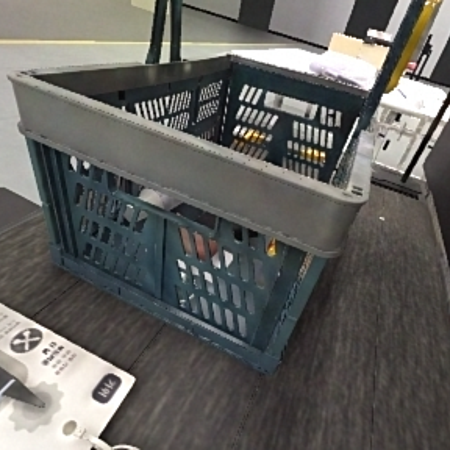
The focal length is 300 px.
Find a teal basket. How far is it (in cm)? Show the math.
Pixel: (152, 158)
Opposite edges: (12, 89), (368, 194)
Size in pixels = sqrt((368 - 12)^2 + (194 - 89)^2) = 371 px
Actual size: about 19.2 cm
Depth = focal length * actual size / size in pixels = 300 * 19.2 / 371 = 15.5 cm
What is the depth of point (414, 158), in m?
0.514
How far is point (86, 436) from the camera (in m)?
0.156
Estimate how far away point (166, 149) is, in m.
0.144
